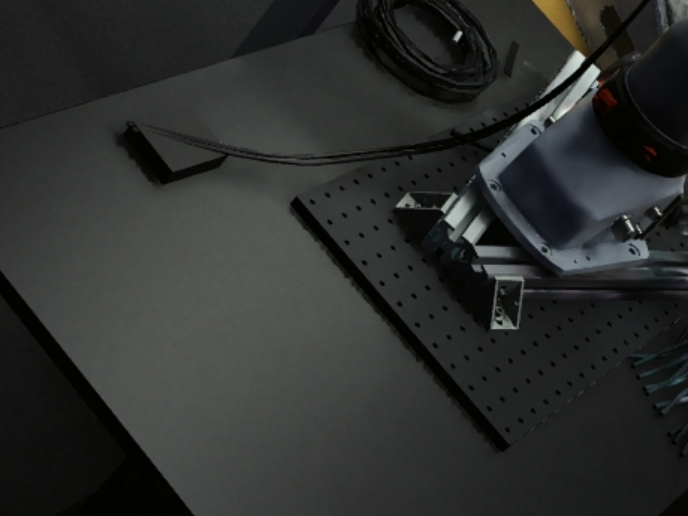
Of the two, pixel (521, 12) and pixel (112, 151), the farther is pixel (521, 12).
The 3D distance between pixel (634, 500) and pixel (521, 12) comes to 72 cm.
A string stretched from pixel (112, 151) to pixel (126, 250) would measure 11 cm.
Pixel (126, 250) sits 159 cm from the camera.
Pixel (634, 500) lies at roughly 177 cm from the camera.
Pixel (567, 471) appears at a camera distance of 174 cm.
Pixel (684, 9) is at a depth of 237 cm.
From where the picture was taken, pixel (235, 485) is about 149 cm away.
